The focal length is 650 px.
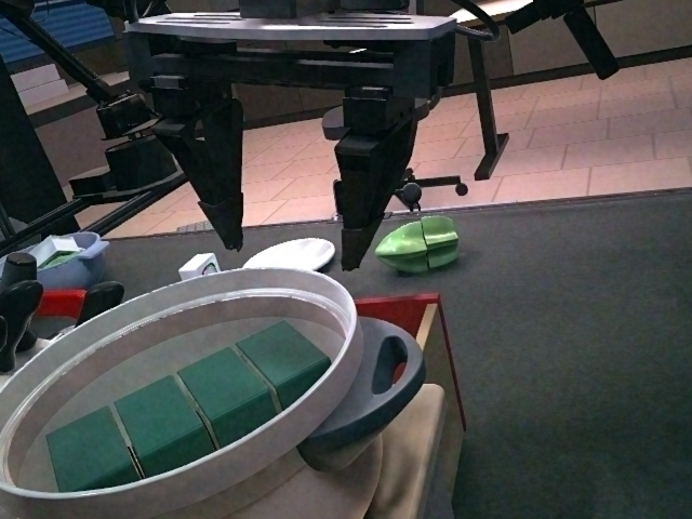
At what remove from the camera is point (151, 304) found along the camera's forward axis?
0.249 m

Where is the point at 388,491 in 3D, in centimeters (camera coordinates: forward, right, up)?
(20.6, 1.4, -7.4)

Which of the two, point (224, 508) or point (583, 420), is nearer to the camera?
point (224, 508)

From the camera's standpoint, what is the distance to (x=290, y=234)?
768 mm

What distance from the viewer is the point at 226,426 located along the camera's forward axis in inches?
7.76

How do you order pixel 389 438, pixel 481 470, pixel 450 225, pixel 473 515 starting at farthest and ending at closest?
pixel 450 225
pixel 481 470
pixel 473 515
pixel 389 438

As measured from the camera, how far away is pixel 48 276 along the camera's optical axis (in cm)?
68.8

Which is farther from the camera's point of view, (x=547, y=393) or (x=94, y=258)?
(x=94, y=258)

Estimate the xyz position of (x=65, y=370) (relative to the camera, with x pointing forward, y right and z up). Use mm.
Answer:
(227, -98, -39)

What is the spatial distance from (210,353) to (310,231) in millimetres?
502

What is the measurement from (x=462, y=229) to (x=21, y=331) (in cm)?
44.8

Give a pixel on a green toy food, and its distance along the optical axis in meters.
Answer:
(437,236), 0.581 meters

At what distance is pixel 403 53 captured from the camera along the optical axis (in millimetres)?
250

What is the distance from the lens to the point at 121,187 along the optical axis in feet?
3.550

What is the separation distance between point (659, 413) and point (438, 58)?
0.239 m

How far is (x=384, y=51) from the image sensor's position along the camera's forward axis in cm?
26.5

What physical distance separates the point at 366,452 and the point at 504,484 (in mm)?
180

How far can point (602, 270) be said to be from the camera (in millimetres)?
516
